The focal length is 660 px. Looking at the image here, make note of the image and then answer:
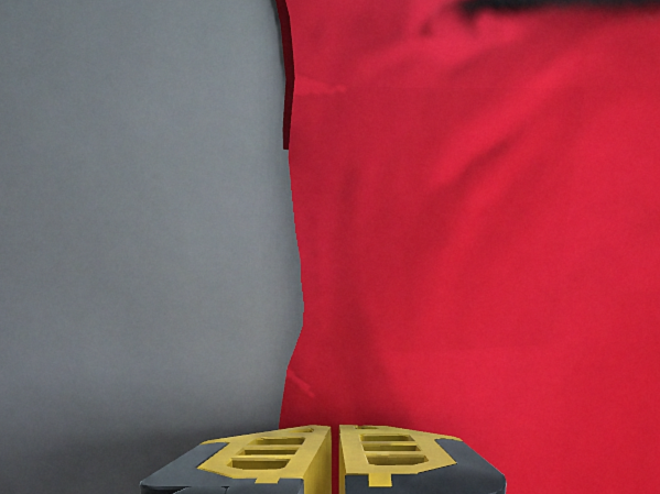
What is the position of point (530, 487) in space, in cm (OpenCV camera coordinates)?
(5.0, 6.1, 16.2)

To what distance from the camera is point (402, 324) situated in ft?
0.48

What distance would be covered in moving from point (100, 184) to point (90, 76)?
23 mm

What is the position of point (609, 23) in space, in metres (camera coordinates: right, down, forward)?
(0.056, -0.045, 0.131)

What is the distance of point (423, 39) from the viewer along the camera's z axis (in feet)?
0.42

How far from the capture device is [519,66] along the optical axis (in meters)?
0.13

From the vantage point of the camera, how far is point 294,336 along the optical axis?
16.4 cm

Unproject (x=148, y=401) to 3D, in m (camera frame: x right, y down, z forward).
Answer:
(-0.044, 0.038, 0.162)

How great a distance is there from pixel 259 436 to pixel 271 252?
4.3 centimetres

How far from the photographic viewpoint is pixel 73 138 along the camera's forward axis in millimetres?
144

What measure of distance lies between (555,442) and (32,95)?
14.4 centimetres

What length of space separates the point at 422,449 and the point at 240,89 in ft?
0.28

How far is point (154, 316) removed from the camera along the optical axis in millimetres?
157

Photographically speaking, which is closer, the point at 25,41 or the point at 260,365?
the point at 25,41

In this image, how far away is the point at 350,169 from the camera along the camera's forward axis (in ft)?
0.45

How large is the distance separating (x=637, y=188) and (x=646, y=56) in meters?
0.03

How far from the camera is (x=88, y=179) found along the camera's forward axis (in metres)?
0.15

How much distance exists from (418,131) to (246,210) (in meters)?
0.05

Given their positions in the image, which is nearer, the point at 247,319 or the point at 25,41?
the point at 25,41

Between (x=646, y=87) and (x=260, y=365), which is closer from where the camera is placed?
(x=646, y=87)

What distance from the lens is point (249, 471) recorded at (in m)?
0.11
